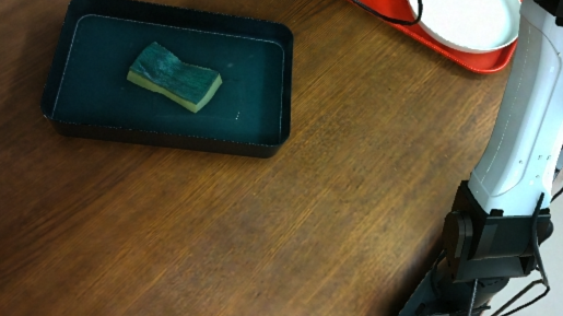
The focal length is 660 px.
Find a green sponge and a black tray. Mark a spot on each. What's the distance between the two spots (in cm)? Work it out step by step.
Green sponge: pixel (163, 66), depth ≈ 77.6 cm
Black tray: pixel (243, 127), depth ≈ 77.9 cm
Offset in the image plane ≈ 11.8 cm
Depth offset = 77.9 - 77.6 = 0.3 cm
Distance = sqrt(offset in the image plane^2 + depth offset^2) = sqrt(11.8^2 + 0.3^2) = 11.8 cm
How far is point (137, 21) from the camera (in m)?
0.82
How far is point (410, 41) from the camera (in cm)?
93.8
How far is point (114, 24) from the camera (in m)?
0.81
